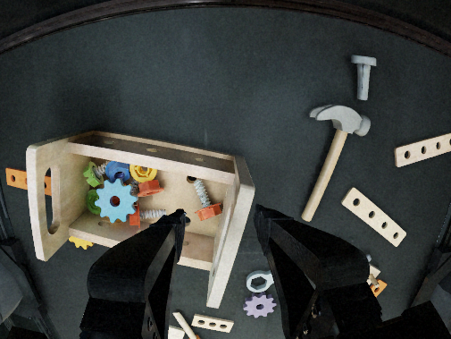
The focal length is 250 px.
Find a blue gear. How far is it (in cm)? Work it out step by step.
Position in the image: (127, 196)
Endpoints: (115, 182), (117, 218)
Span in pixels = √((117 - 115)² + (218 - 182)²) = 36 px
Actual span ≈ 4.3 cm
Depth = focal length × actual span / span in pixels = 250 × 4.3 / 36 = 29.9 cm
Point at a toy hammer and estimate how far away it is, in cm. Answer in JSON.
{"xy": [343, 126], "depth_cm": 25.3}
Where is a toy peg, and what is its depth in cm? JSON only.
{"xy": [365, 75], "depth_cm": 23.3}
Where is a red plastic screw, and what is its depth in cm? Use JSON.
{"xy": [205, 203], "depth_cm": 29.6}
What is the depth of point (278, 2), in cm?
21.3
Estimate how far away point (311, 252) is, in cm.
7.9
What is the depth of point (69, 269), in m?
0.40
